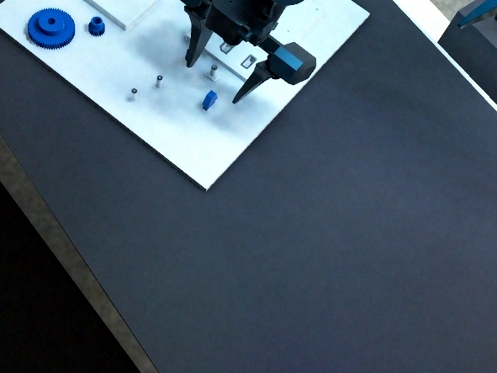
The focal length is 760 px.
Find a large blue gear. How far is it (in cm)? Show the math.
Pixel: (42, 32)
Edges: (27, 28), (75, 28)
Apparent size = 75 − 27 = 48 px
Real size ≈ 6.3 cm
Distance = focal length × real size ÷ apparent size = 760 × 6.3 ÷ 48 = 99.8 cm
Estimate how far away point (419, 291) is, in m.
0.934
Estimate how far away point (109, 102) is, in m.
0.988
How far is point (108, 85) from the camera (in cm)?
99.9
